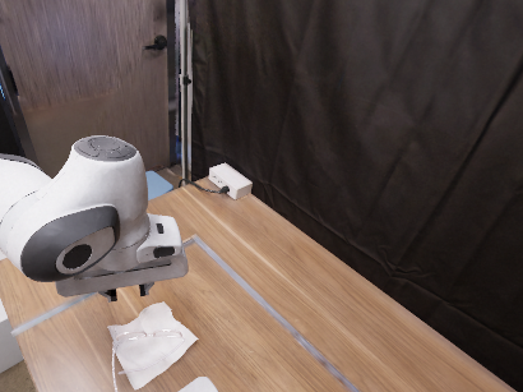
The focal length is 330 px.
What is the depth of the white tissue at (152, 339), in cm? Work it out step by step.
Actual span ~ 12.4 cm
Edges: (139, 314), (167, 367)
Span in the image = sqrt((167 - 139)**2 + (367 - 314)**2) = 60 px
Depth = focal length * actual span / span in the image = 330 * 12.4 / 60 = 68.2 cm
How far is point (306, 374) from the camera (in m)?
0.658
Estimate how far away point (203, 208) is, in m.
1.015
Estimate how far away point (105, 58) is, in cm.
190.3
